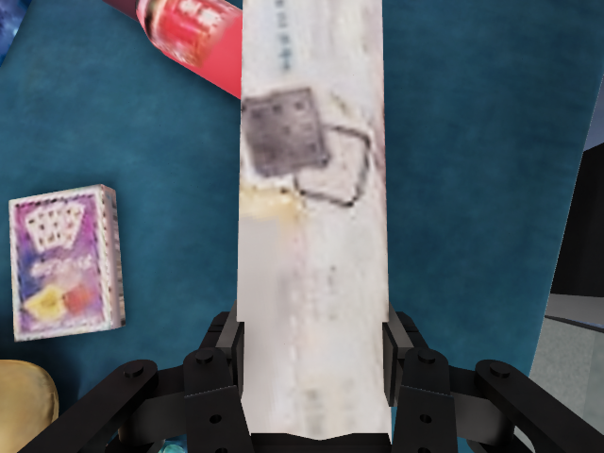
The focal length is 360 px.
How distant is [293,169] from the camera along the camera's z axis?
0.439 feet

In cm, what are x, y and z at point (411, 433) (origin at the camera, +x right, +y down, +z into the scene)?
(2.2, 4.2, 7.3)

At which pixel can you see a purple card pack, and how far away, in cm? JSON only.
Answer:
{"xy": [56, 255], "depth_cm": 23.2}

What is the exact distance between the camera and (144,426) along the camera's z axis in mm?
98

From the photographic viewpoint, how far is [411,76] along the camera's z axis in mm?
264

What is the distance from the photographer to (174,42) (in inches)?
8.98

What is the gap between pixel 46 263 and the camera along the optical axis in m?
0.231

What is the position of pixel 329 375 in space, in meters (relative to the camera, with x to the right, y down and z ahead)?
(0.010, 0.052, 0.126)

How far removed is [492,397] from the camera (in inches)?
3.71

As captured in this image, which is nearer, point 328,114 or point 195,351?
point 195,351

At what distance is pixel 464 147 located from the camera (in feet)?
0.842

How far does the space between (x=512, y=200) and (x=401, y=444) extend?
0.752 feet

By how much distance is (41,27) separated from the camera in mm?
273

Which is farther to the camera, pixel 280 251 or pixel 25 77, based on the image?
pixel 25 77

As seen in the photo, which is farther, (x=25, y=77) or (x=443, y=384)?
(x=25, y=77)

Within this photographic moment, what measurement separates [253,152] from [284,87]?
0.028 meters

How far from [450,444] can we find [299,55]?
131 mm
